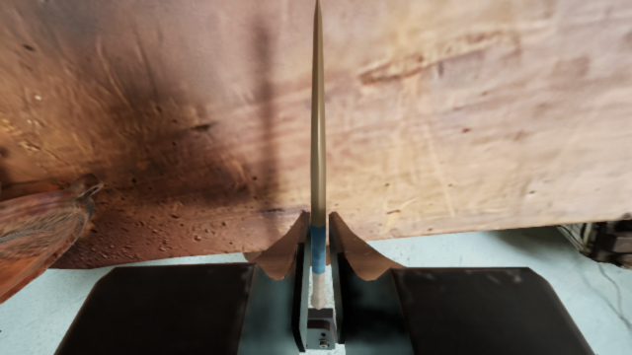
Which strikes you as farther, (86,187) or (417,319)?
(86,187)

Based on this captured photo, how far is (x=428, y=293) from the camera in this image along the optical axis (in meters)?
0.030

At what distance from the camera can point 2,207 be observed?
13.4 centimetres

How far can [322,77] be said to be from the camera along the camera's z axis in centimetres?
9.8

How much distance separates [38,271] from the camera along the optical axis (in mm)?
228

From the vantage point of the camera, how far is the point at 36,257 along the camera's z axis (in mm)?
211

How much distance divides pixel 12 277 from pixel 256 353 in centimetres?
30.8

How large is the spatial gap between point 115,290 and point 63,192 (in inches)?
8.06

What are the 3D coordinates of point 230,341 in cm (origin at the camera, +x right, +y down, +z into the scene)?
(-0.9, 1.8, 2.7)

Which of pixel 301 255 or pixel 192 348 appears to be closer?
pixel 192 348

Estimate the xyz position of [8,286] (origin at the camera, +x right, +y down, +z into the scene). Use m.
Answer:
(-0.265, 0.094, 0.211)

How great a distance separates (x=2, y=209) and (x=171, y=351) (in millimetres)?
189

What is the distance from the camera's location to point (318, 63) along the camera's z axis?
9.3 cm

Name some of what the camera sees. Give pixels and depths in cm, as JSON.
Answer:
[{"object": "rusty pump", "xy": [51, 217], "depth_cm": 17.9}]

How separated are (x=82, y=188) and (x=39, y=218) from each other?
30 millimetres

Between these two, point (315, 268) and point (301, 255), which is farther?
point (315, 268)

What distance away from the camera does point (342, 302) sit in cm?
7.7

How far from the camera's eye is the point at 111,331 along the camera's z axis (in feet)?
0.090
